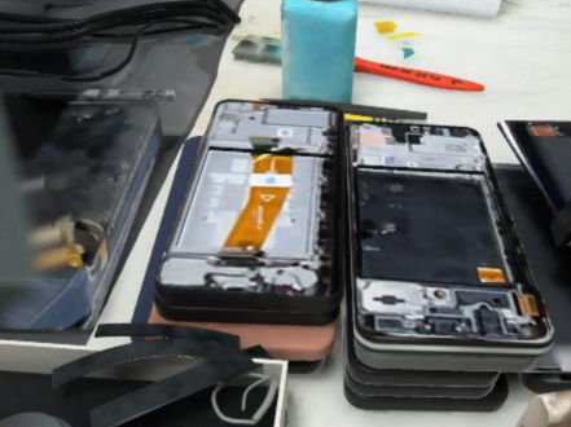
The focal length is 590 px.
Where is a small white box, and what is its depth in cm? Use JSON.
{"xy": [183, 366], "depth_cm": 21.3}
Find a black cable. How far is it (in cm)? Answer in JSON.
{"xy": [64, 27], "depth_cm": 46.5}
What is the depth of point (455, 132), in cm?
33.0
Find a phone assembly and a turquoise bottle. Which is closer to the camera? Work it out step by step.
Phone assembly: at (260, 186), depth ~ 27.9 cm
Turquoise bottle: at (321, 40), depth ~ 39.2 cm
Depths: 27.9 < 39.2
Closer: phone assembly
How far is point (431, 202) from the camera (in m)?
0.282
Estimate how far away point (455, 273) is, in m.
0.245
